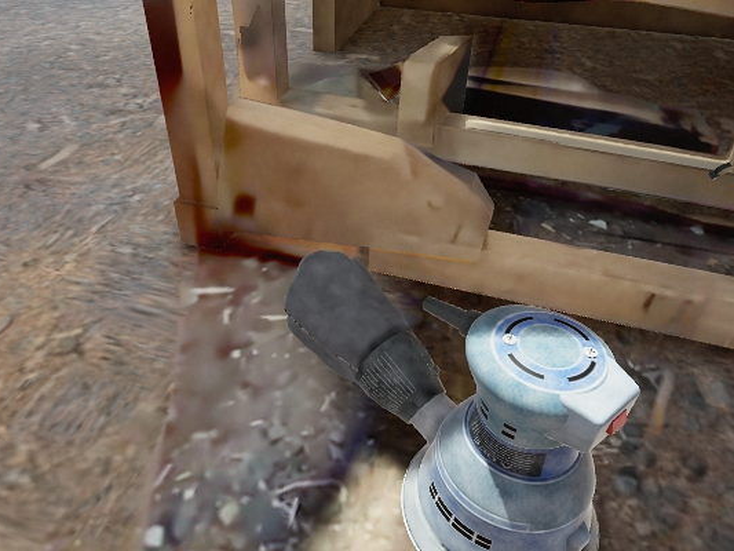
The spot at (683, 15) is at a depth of 1138 mm.
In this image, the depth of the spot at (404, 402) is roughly 403 mm.
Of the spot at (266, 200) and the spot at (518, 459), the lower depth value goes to the spot at (518, 459).
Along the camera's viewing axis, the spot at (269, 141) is 483 mm out.
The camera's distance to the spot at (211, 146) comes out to 527 mm.
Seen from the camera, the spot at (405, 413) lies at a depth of 406 mm.
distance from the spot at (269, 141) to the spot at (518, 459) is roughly 307 mm
